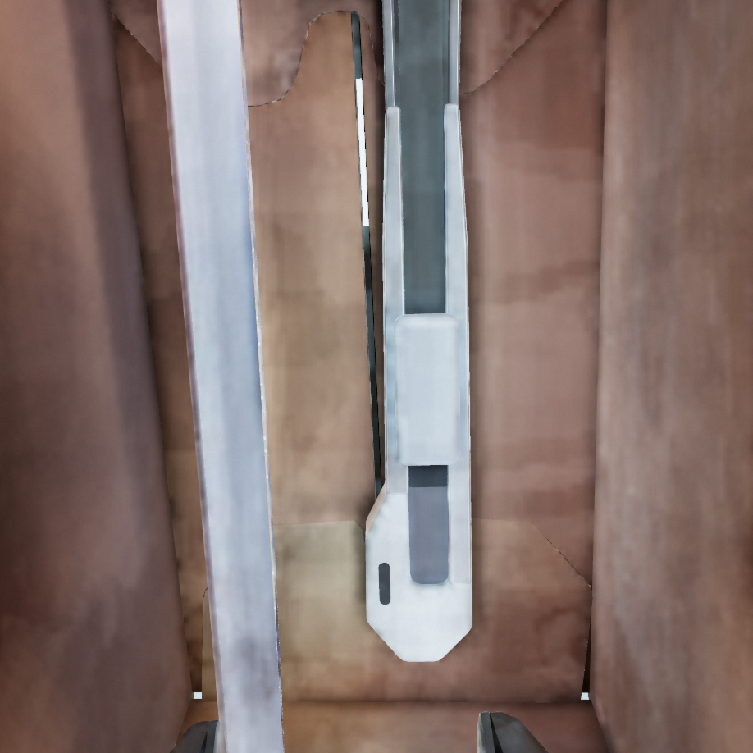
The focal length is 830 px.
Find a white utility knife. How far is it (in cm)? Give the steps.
Location: (417, 141)
Opposite edges: (383, 302), (468, 302)
Size in the image = 468 - 383 = 85 px
True size ≈ 1.8 cm
Depth = focal length · true size / size in the image = 830 · 1.8 / 85 = 17.6 cm
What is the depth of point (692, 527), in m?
0.134
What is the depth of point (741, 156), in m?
0.110
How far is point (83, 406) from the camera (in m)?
0.152
